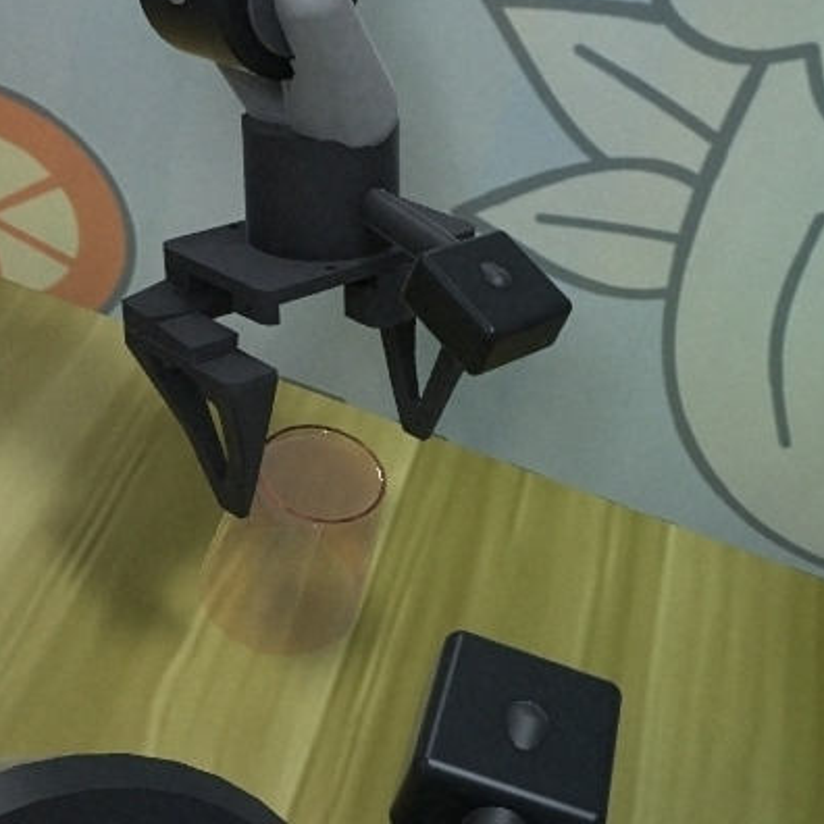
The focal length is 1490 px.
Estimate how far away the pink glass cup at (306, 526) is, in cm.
61.9
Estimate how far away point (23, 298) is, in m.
0.733
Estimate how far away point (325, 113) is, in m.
0.507
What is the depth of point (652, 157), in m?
0.671
